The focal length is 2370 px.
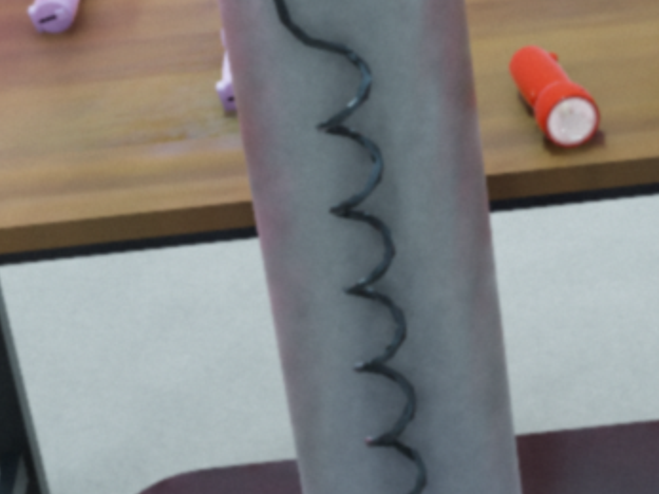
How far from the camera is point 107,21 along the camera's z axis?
207.8 centimetres

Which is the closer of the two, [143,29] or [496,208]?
[496,208]

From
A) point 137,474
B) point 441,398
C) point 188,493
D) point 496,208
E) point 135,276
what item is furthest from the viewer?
point 135,276

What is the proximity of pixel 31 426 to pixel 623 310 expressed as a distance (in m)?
0.794

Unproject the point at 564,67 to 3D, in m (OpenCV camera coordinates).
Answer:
(0.189, -0.144, 1.893)

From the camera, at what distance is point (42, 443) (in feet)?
9.357

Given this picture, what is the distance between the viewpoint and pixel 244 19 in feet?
4.824

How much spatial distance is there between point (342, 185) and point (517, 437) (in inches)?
23.24

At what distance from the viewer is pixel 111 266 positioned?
3189mm

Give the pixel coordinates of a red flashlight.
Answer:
[561, 103]

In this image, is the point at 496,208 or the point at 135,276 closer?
the point at 496,208

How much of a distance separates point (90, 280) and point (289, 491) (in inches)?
47.23

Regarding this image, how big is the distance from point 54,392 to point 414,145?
1522 millimetres

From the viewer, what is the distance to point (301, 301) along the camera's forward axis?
1.566m

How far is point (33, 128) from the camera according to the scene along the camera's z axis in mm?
1920

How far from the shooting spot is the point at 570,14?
1.975 meters

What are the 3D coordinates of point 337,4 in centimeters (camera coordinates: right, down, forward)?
(0.5, -14.7, 143.5)

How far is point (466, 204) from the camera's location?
1.544 m
